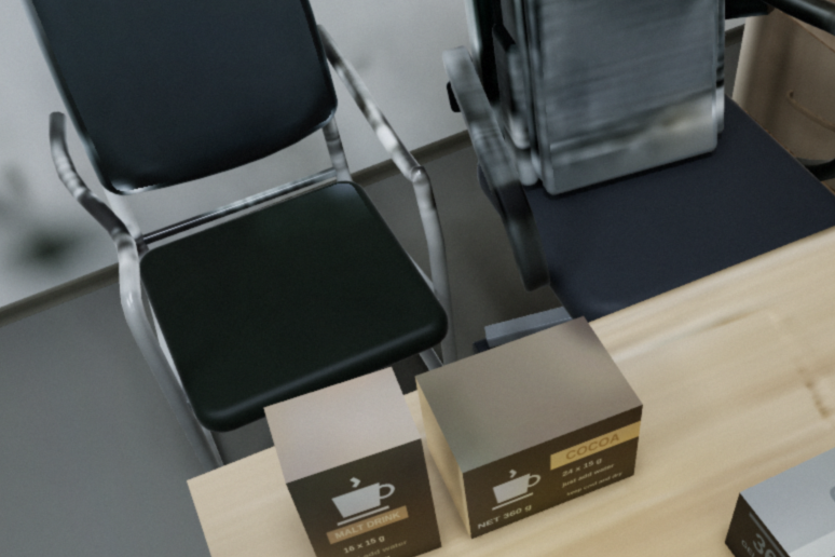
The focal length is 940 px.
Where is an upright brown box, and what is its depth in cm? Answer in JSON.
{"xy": [356, 487], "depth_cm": 65.6}
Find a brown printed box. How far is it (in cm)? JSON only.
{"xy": [565, 425], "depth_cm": 70.4}
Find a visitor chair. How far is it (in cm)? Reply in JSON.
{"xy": [138, 58], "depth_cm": 141.8}
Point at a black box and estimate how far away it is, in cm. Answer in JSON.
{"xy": [816, 514], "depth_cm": 67.2}
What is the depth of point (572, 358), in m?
0.742
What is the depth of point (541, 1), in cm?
131.5
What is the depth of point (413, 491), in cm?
68.6
